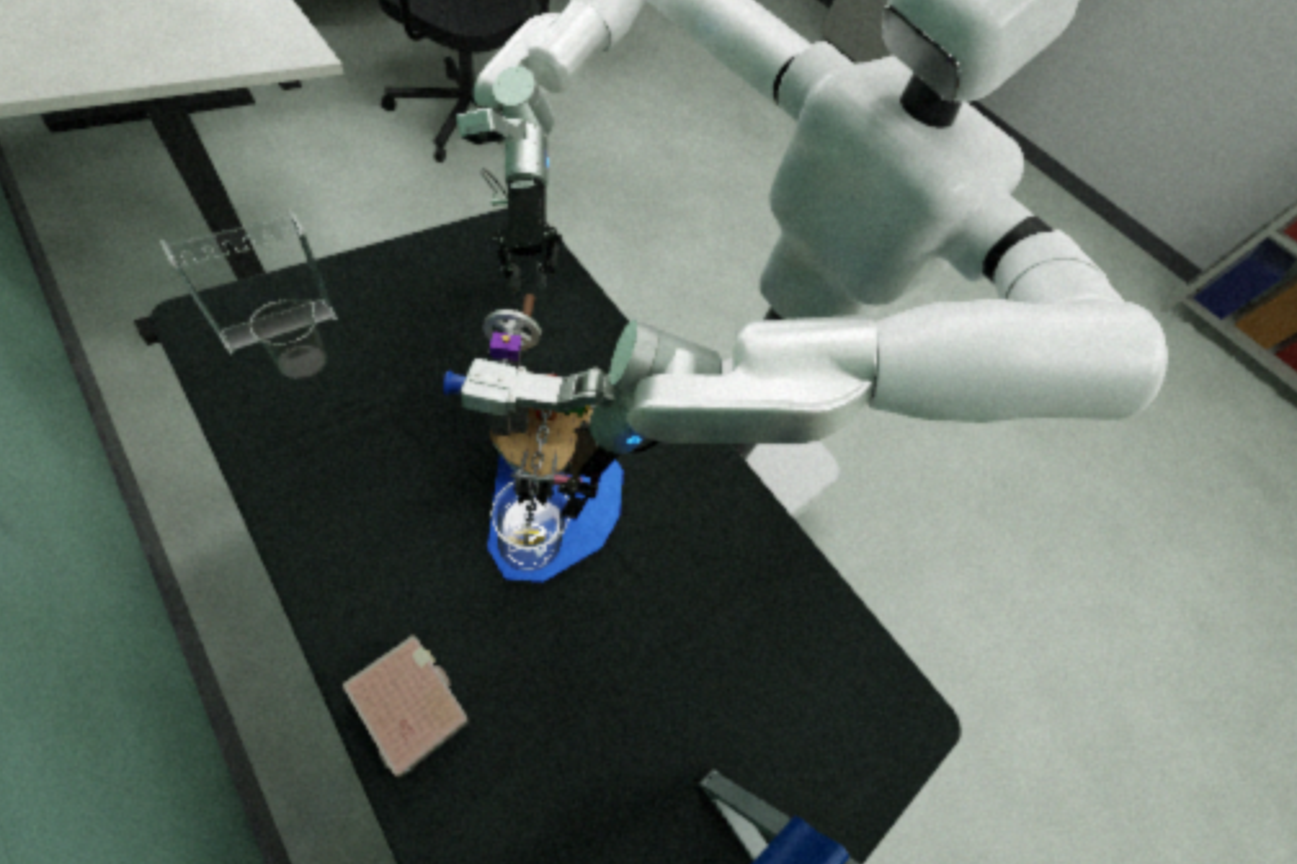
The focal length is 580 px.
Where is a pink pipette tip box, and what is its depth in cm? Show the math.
Position in the image: (388, 689)
Edges: (374, 660), (435, 748)
Span in the image = √((435 - 374)² + (748 - 660)²) = 107 px
Actual span ≈ 11.8 cm
Distance = focal length · actual span / span in the image = 580 · 11.8 / 107 = 64.0 cm
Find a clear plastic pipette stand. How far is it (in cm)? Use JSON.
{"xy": [197, 246], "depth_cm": 74.6}
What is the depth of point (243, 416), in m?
0.82
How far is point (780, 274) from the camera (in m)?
0.94
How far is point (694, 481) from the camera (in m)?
0.94
